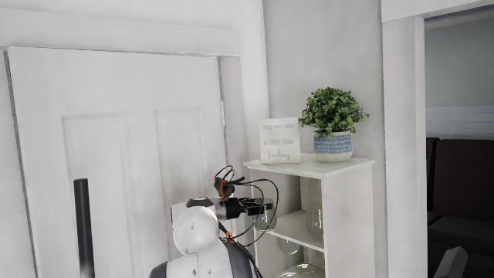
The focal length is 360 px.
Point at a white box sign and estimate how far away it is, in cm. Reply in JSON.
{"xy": [285, 132], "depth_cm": 133.4}
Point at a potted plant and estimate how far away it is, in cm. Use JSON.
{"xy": [333, 140], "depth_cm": 128.7}
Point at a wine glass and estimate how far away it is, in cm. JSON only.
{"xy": [308, 267], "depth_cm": 157.7}
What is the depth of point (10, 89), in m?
1.09
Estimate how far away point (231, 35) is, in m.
1.56
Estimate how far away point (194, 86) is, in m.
1.45
